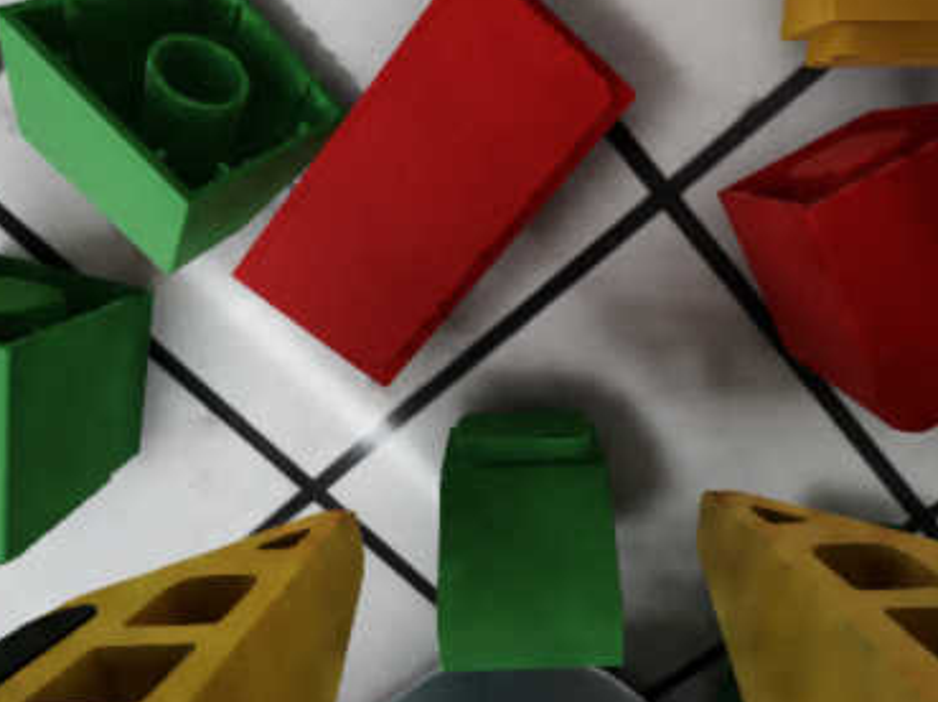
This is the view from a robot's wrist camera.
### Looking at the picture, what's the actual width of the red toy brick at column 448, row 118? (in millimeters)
32

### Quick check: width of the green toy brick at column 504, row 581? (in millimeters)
32

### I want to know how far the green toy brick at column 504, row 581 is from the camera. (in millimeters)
89

